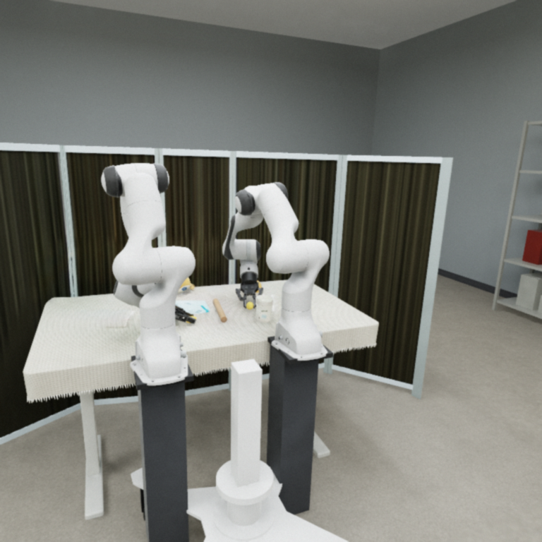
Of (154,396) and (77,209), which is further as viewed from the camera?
(77,209)

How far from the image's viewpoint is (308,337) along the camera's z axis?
1479 millimetres

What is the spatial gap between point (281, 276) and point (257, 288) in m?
0.599

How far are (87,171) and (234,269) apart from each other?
916 mm

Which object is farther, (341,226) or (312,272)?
(341,226)

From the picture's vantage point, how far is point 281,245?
56.79 inches

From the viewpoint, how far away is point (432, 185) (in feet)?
7.659

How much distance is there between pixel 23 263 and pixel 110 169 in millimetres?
924

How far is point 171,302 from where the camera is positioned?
4.387 ft

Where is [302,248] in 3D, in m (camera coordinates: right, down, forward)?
(0.109, -0.080, 1.467)

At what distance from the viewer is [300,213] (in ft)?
8.308

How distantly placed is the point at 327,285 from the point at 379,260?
37.5cm

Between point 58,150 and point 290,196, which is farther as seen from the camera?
point 290,196

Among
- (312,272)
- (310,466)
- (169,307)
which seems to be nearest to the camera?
(169,307)

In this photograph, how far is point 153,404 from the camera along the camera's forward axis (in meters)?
1.371

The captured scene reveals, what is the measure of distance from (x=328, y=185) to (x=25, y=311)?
1.765 meters

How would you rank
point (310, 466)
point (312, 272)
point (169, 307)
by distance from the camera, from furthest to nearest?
1. point (310, 466)
2. point (312, 272)
3. point (169, 307)

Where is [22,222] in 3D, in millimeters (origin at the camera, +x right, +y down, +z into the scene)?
(-1141, -222, 1940)

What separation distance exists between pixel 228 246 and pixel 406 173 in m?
1.139

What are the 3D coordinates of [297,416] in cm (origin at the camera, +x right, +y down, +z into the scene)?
(10.1, 55.1, 160.8)

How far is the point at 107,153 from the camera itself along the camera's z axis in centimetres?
205.6

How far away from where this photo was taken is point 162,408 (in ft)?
4.552

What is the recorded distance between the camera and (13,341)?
2006 millimetres
